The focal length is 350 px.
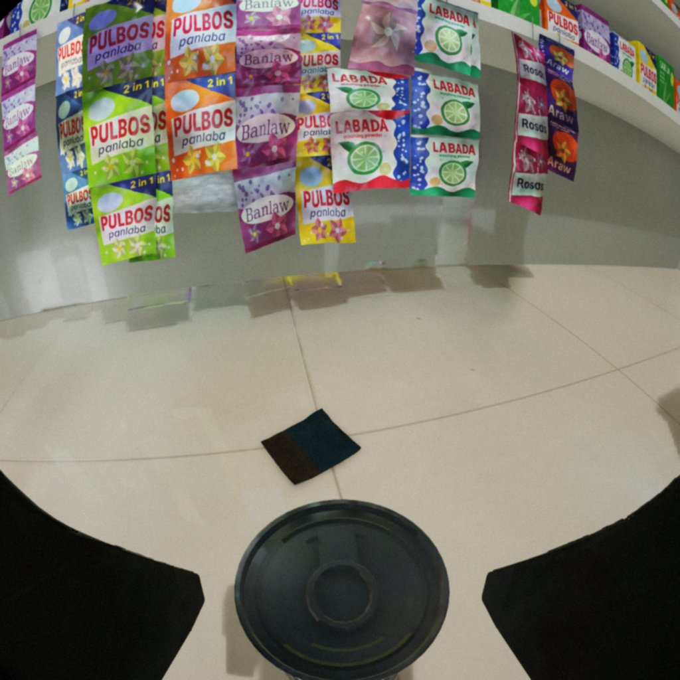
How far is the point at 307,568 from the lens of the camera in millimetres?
78

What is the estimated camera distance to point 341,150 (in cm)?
50.4

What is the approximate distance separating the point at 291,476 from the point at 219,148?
0.478m

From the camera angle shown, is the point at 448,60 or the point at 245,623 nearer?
the point at 245,623

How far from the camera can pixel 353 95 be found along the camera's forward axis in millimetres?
463

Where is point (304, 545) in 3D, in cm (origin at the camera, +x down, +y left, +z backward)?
(5.6, 1.0, -8.5)

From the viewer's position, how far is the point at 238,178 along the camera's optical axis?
0.508m

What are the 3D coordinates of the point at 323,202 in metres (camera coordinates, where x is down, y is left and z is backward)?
(-0.232, 0.028, -0.562)

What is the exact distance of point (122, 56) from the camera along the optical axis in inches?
13.47

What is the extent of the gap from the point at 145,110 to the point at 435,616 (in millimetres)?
635

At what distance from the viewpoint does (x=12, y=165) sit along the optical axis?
36.7 cm

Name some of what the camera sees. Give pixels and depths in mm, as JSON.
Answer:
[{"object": "dark square sheet", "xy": [320, 440], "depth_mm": 416}, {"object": "hanging detergent sachets", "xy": [433, 112], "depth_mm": 509}, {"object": "can", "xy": [377, 562], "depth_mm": 80}]

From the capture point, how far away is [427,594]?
0.070 metres

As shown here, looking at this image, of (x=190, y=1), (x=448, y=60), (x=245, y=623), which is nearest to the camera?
(x=245, y=623)

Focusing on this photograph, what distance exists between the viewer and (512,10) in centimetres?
47.7

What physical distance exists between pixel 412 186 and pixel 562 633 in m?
0.639

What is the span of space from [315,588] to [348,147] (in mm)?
566
